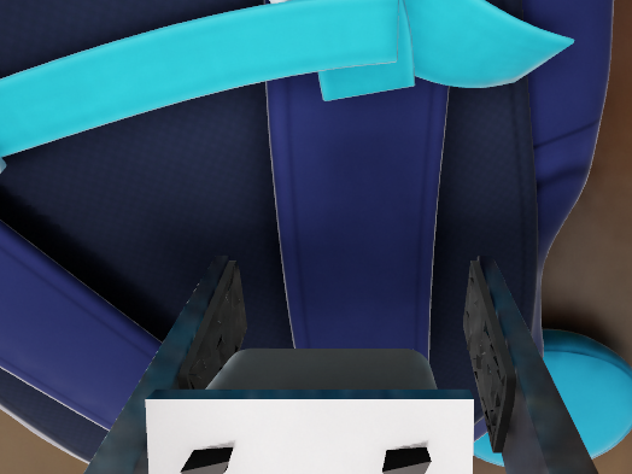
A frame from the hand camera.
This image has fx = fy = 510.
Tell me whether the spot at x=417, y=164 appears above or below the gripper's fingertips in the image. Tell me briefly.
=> In the image, the spot at x=417, y=164 is above the gripper's fingertips.
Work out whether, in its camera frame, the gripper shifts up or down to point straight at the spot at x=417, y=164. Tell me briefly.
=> Needs to go up.
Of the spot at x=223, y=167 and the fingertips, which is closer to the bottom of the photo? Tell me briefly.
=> The fingertips are nearer the bottom of the photo than the spot at x=223, y=167.
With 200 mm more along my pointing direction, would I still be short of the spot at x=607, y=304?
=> no
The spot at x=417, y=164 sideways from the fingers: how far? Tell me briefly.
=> Roughly 18 mm right for the spot at x=417, y=164.
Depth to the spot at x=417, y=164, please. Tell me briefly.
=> About 148 mm.
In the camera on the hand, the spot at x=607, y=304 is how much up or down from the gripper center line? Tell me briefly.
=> Just 63 mm down.
